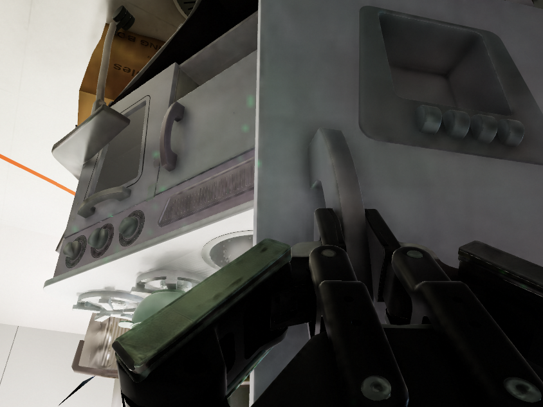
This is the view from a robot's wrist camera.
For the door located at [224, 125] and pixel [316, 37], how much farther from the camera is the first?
Just about 0.303 m.

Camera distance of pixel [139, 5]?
1.193 m or so.

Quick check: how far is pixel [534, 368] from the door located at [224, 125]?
About 0.514 m apart.

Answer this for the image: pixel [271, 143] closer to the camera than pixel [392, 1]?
Yep.

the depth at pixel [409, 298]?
0.126 m.

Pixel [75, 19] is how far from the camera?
Depth: 1.233 m.

